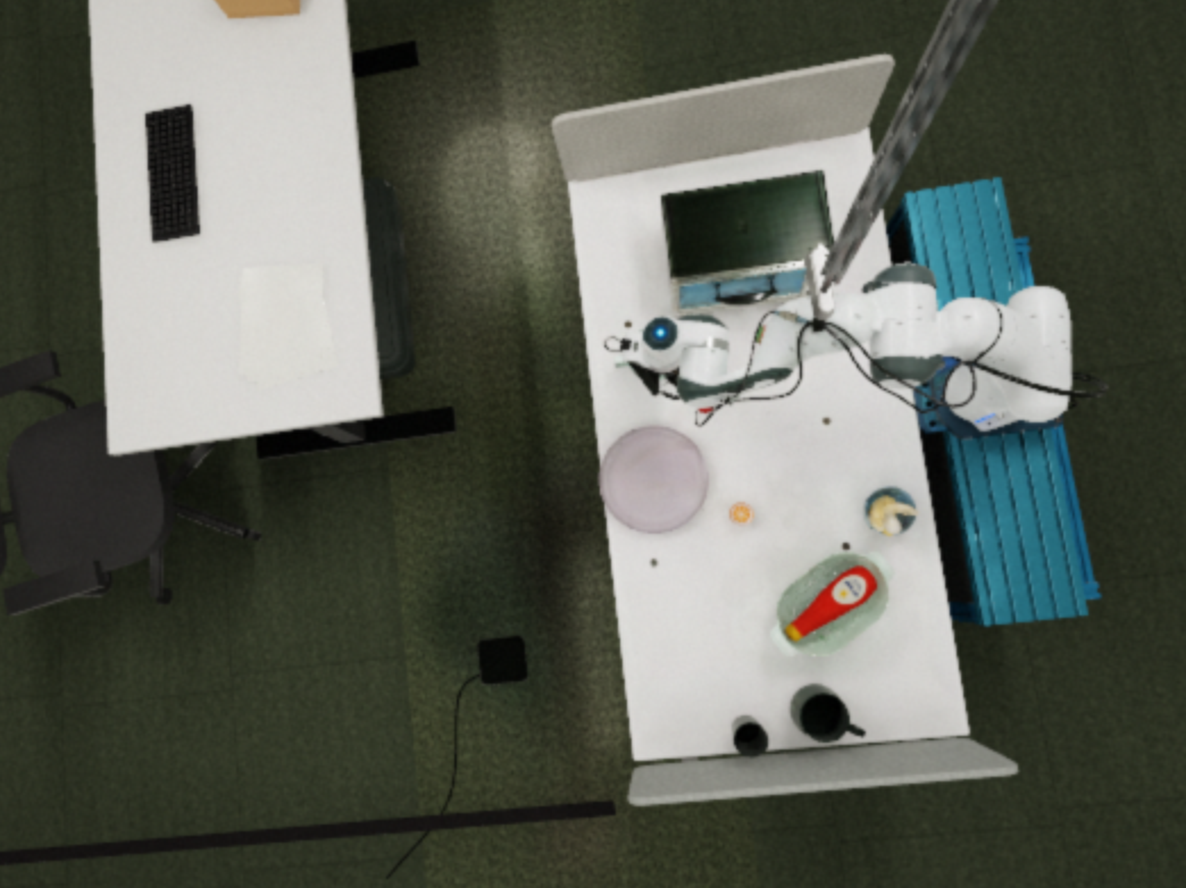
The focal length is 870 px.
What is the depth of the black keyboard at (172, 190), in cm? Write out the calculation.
Actual size ≈ 35.4 cm
Edges: (169, 109), (175, 238)
Size in the image = √((175 - 169)² + (238 - 109)²) = 129 px
Distance = focal length × actual size / size in the image = 870 × 35.4 / 129 = 238.7 cm
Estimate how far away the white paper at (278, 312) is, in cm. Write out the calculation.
Actual size ≈ 30.1 cm
Edges: (271, 266), (290, 379)
Size in the image = √((290 - 271)² + (379 - 266)²) = 115 px
Distance = focal length × actual size / size in the image = 870 × 30.1 / 115 = 227.7 cm
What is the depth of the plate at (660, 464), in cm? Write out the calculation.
Actual size ≈ 26.8 cm
Edges: (654, 424), (654, 533)
Size in the image = 533 - 424 = 109 px
Distance = focal length × actual size / size in the image = 870 × 26.8 / 109 = 213.9 cm
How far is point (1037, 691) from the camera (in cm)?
250.4
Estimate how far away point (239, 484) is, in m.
2.940
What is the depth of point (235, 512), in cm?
293.0
